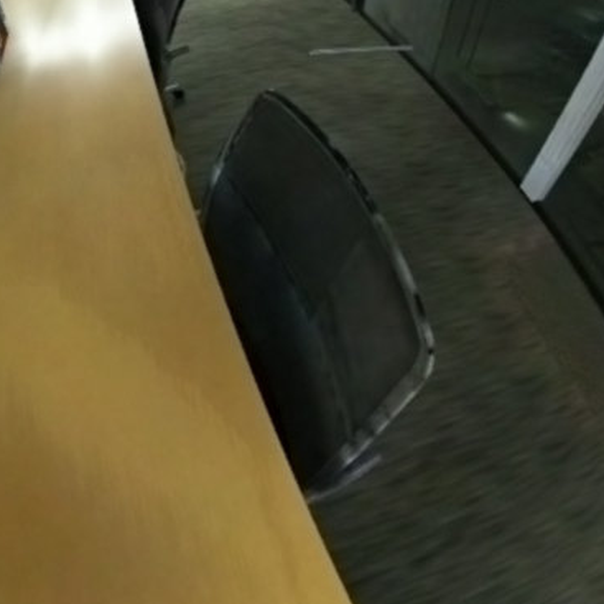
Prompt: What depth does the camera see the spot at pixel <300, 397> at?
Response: Looks like 72.9 centimeters.

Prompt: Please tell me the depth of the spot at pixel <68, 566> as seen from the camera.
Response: Somewhere near 44.2 centimeters.

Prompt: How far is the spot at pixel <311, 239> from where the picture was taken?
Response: It's roughly 63.2 centimeters from the lens.

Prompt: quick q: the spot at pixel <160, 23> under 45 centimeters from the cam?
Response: no

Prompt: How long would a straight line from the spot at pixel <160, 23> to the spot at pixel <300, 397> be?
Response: It's about 108.5 centimeters.

